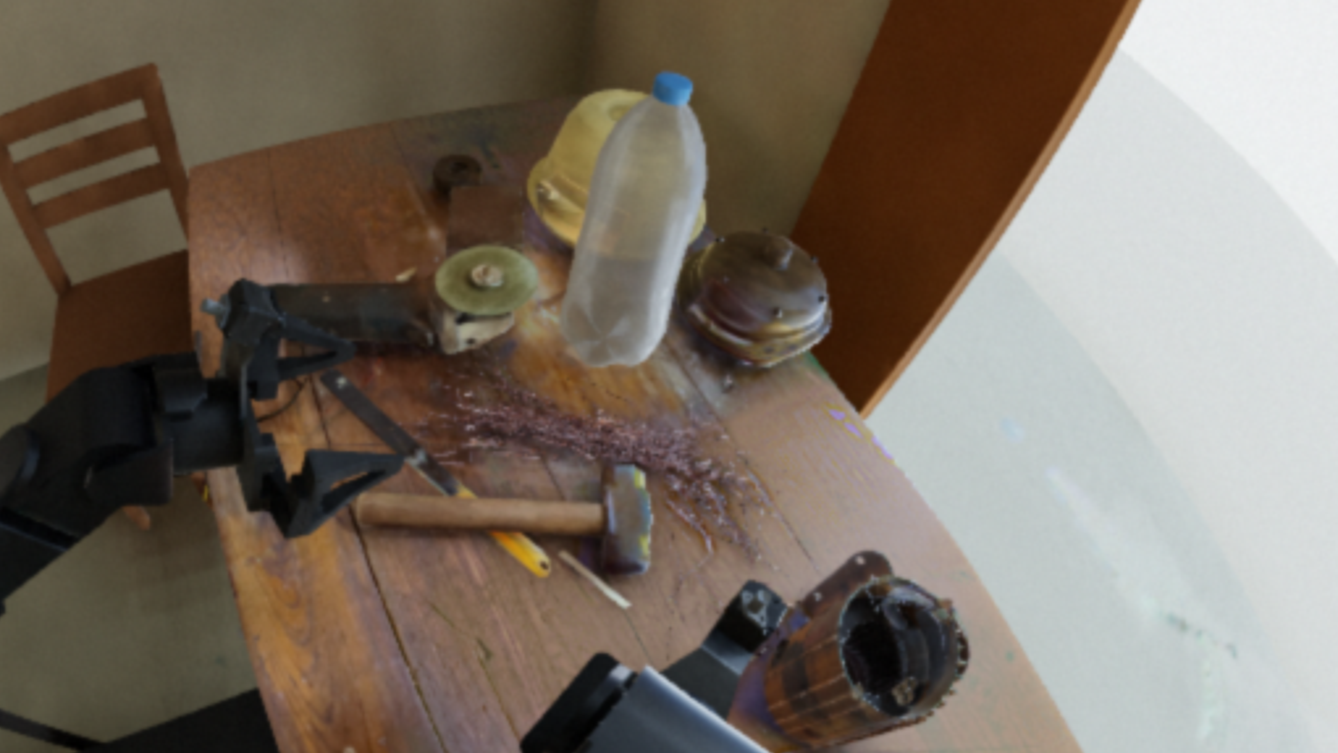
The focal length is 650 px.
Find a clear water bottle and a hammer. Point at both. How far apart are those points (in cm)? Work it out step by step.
Clear water bottle: at (638, 221), depth ~ 54.3 cm
Hammer: at (623, 484), depth ~ 59.1 cm
Difference across the image ~ 22.9 cm
Depth difference = 59.1 - 54.3 = 4.8 cm
Total distance = sqrt(difference across the image**2 + depth difference**2) = sqrt(22.9**2 + 4.8**2) = 23.4 cm
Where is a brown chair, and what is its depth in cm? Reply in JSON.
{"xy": [95, 310], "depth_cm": 101.6}
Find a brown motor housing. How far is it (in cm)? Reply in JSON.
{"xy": [909, 630], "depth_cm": 46.6}
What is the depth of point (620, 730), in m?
0.19
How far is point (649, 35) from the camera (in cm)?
131.7
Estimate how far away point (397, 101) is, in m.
1.46
